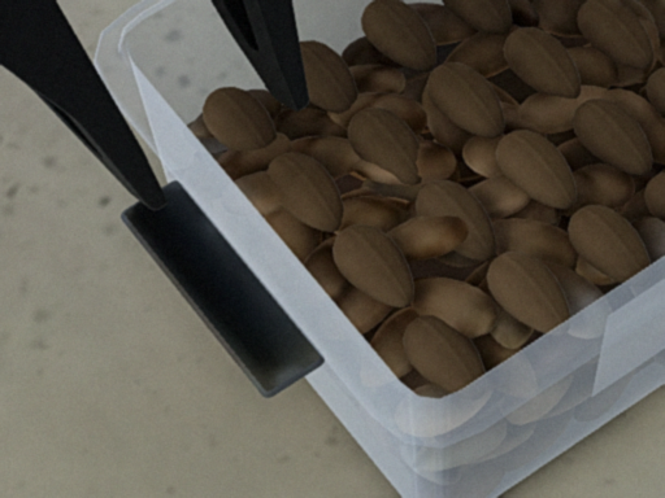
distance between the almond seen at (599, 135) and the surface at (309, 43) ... 0.072m
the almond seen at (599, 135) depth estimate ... 0.560m
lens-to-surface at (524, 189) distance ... 0.547m
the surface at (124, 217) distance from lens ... 0.542m
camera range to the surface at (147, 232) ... 0.540m
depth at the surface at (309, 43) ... 0.572m
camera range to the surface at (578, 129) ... 0.563m
